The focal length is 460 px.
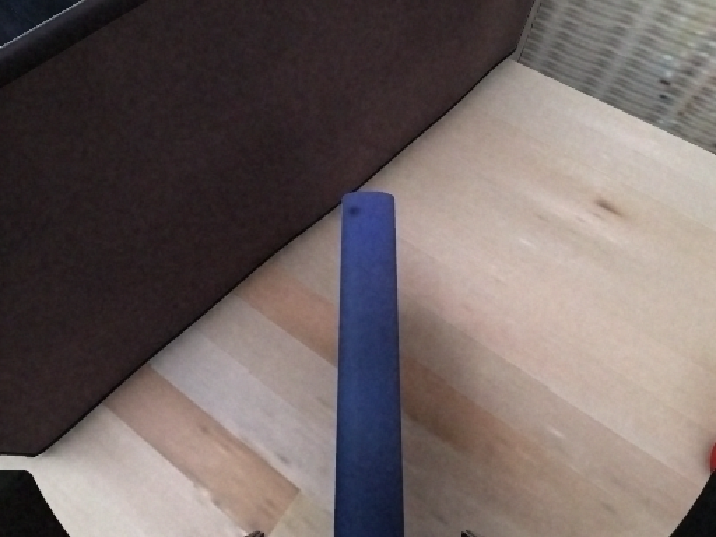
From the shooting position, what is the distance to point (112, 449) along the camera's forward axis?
268 mm

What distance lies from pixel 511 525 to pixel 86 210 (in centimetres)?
25.6

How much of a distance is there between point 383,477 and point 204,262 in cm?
17.0

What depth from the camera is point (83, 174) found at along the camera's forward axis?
16.1 centimetres

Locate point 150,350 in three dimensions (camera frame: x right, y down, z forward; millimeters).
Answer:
(-126, 49, 280)

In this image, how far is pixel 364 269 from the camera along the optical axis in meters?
0.155

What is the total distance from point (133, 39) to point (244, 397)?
0.202m

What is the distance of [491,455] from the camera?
0.867ft

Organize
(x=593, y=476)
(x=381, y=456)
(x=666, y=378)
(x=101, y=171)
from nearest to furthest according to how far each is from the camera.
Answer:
(x=381, y=456) < (x=101, y=171) < (x=593, y=476) < (x=666, y=378)

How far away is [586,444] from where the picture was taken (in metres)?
0.266

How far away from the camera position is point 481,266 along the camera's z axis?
31.2 cm

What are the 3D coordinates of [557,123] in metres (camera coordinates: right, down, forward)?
(0.155, -0.112, 0.360)

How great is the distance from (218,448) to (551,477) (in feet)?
0.621

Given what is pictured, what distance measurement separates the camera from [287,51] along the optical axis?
191 millimetres

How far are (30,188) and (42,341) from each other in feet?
0.278

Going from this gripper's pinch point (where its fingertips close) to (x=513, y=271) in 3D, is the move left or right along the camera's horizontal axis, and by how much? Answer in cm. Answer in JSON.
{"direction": "right", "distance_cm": 10.3}

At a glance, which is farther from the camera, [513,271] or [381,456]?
[513,271]

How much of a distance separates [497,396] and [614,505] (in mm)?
81

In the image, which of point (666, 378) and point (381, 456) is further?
point (666, 378)

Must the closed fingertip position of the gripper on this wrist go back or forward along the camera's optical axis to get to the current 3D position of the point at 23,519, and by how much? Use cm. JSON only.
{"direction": "back", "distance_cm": 9.6}

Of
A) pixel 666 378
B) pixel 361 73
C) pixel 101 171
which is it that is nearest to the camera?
pixel 101 171

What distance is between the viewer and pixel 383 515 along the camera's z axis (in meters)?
0.126

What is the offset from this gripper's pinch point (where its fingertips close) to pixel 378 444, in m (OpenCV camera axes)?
(0.004, -0.034, -0.009)

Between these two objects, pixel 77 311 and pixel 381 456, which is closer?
pixel 381 456

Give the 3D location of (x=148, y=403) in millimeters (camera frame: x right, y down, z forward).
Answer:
(-125, 81, 278)

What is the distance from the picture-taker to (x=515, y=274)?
0.309 metres

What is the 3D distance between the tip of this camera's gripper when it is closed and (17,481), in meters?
0.121
